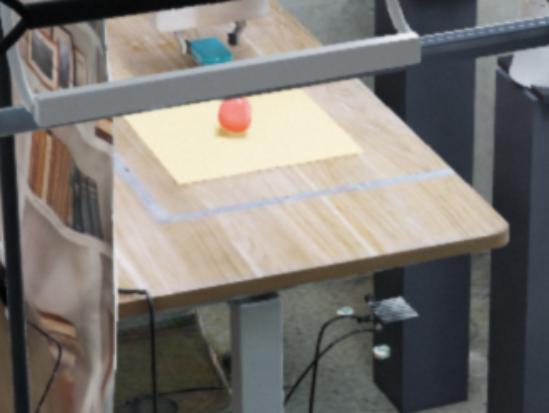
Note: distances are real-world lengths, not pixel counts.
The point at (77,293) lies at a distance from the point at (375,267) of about 1.6 feet.
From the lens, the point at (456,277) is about 16.2 feet away.
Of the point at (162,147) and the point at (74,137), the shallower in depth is the point at (74,137).
